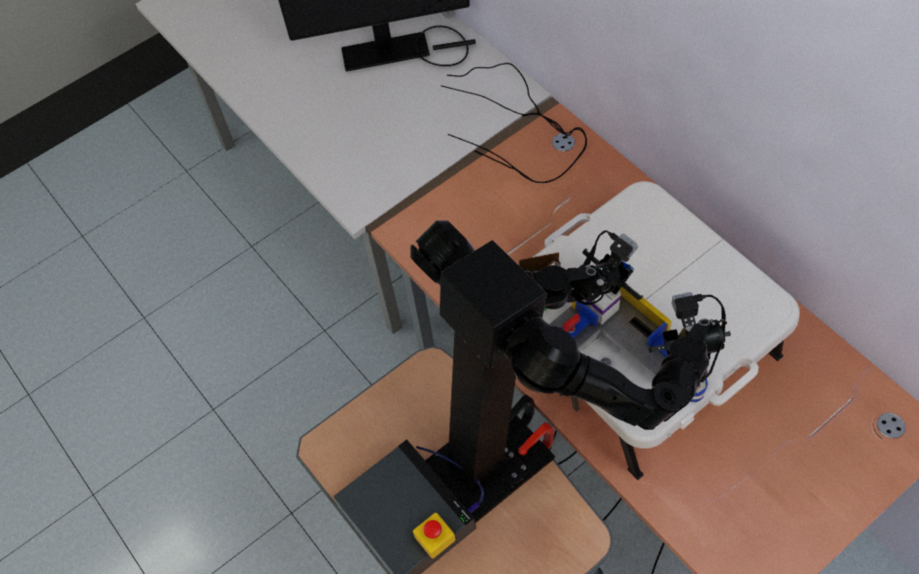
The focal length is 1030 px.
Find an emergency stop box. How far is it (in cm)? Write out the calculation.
Location: (427, 534)
Edge pixels: (423, 521), (445, 548)
Size in the image = √((445 − 423)² + (548 − 521)²) = 35 px
Actual size ≈ 7.3 cm
Distance from the camera = focal length × actual size / size in the image = 1030 × 7.3 / 35 = 214.8 cm
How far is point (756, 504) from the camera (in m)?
2.321
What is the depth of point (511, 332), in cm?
176.4
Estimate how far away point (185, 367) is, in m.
3.440
